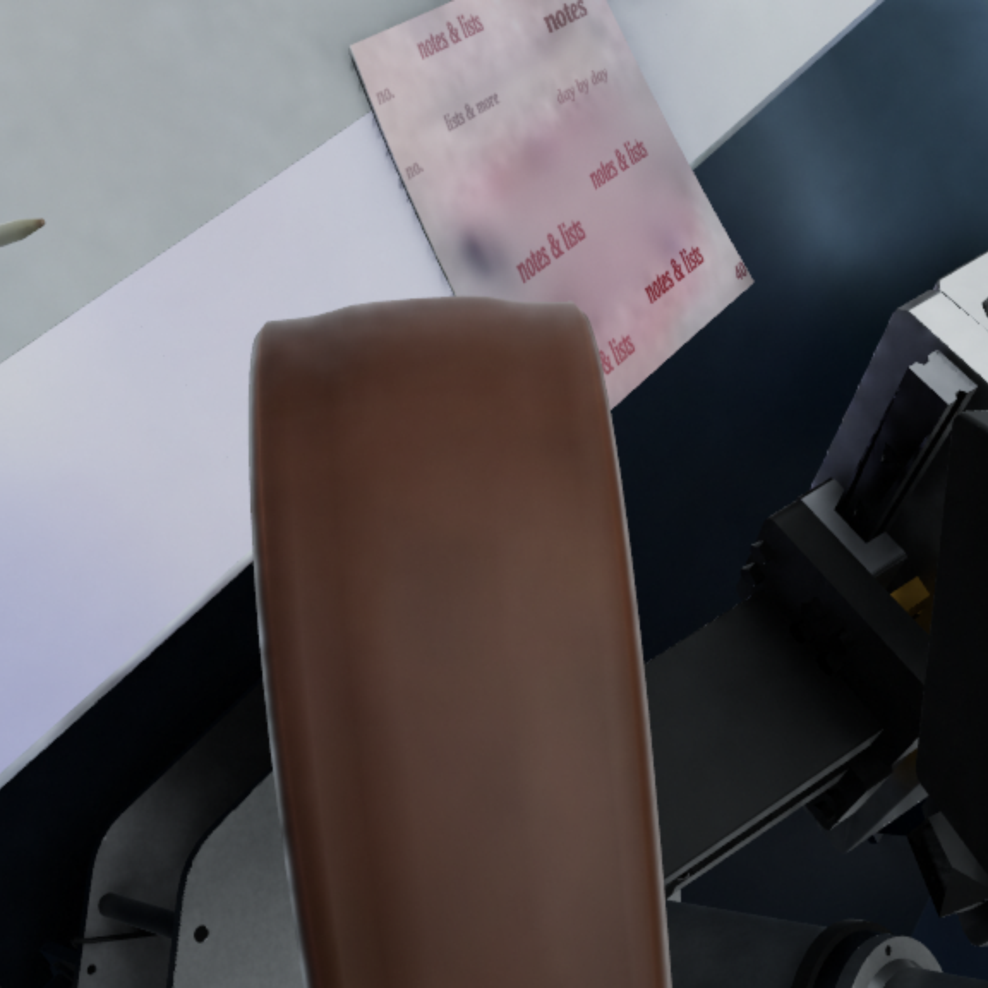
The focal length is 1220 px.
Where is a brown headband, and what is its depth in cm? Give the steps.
Pixel: (455, 548)
Edge pixels: (262, 668), (639, 633)
Apparent span = √((639 - 262)² + (668 - 633)²) = 379 px
True span ≈ 2.7 cm
Depth = focal length × true span / apparent span = 1220 × 2.7 / 379 = 8.7 cm
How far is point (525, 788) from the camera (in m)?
0.077
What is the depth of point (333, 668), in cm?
8.5
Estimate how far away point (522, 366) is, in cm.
10.9
